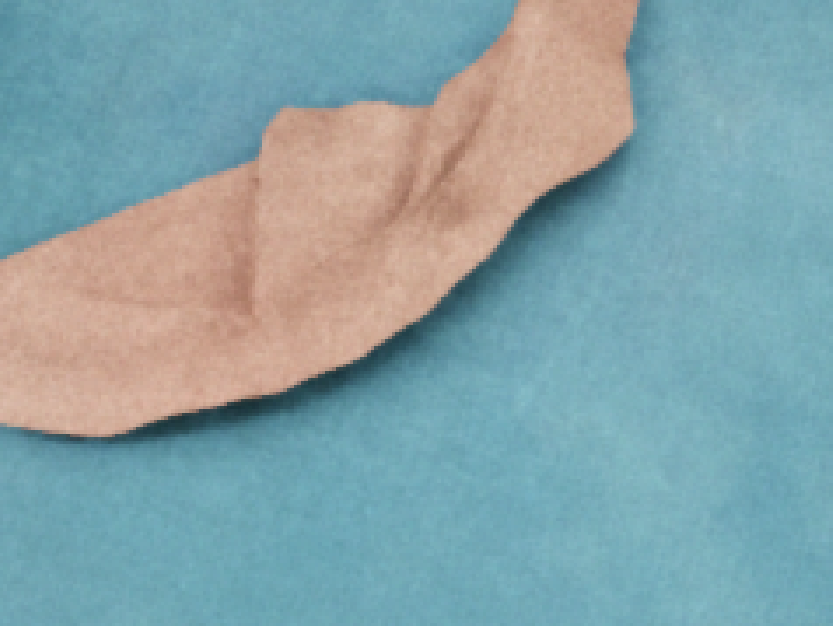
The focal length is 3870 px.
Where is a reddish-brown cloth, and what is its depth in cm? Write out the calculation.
Location: (313, 211)
Endpoints: (7, 423), (636, 5)
Size in pixels = sqrt((636 - 7)^2 + (423 - 5)^2) = 755 px
Real size: about 31.7 cm
Distance from the camera = focal length * real size / size in pixels = 3870 * 31.7 / 755 = 162.5 cm
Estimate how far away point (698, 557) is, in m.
1.547
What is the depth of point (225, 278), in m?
1.571
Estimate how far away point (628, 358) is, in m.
1.581
